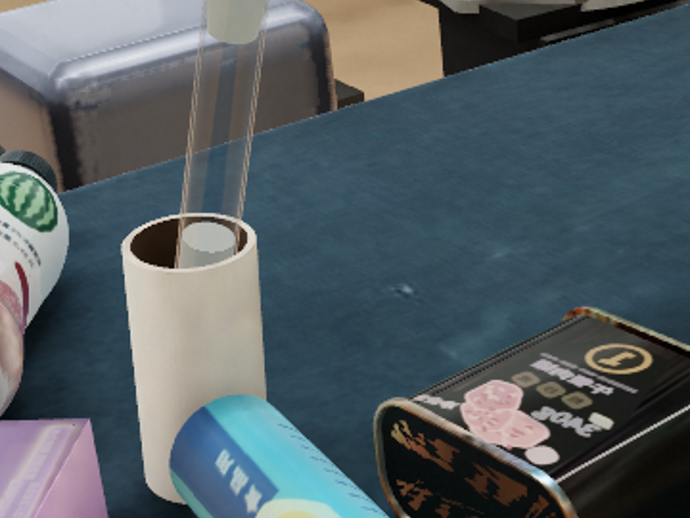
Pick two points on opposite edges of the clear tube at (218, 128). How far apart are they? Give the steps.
Real size ≈ 2.0 cm
Opposite edges: (189, 125), (252, 132)
Size in the image = √((252 - 189)² + (132 - 125)²) = 63 px
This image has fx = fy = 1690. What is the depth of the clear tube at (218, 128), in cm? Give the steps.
Distance from the camera = focal length · real size / size in the image = 1690 · 2.0 / 63 = 53.7 cm
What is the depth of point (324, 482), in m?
0.533
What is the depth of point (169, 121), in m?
1.077
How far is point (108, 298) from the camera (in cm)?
77.6
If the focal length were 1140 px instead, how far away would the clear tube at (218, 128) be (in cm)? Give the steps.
Distance from the camera = focal length · real size / size in the image = 1140 · 2.0 / 63 = 36.2 cm
